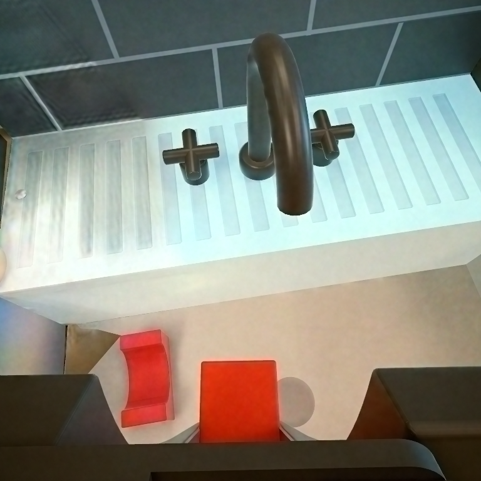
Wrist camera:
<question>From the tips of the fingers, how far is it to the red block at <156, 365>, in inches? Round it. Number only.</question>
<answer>5</answer>
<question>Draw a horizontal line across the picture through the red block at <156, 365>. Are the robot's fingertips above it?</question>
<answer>no</answer>
